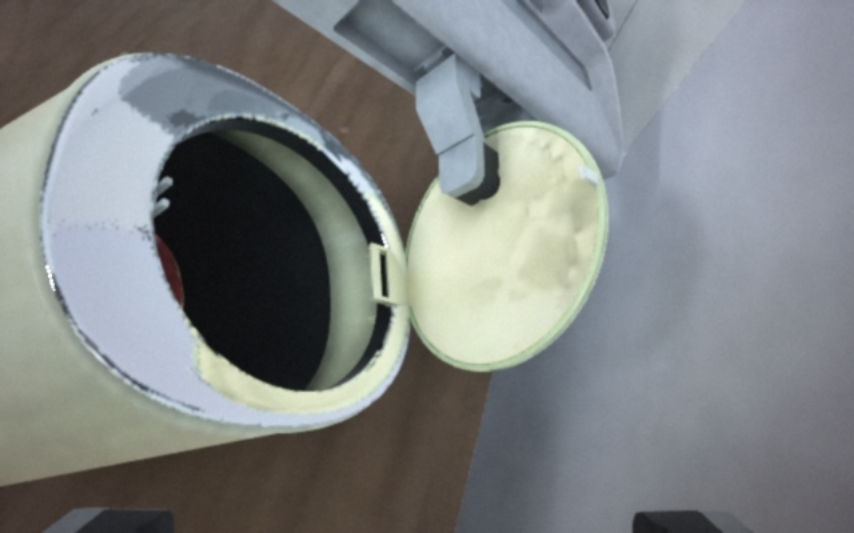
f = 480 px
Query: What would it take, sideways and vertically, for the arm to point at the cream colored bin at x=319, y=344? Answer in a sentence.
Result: To point right at the cream colored bin, I need to shift 3.8 centimeters left and 1.4 centimeters up.
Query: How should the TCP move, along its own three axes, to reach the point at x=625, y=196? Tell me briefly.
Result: Go 15.0 centimeters right, 9.2 centimeters up and 25.6 centimeters forward.
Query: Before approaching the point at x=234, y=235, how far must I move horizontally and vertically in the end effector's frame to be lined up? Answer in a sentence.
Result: It's 8.3 centimeters left and 6.0 centimeters up in the gripper's frame.
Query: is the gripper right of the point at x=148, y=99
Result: Yes
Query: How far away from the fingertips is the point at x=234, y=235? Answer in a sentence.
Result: Distance from the claw tips to the point at x=234, y=235 is estimated at 17.6 centimeters.
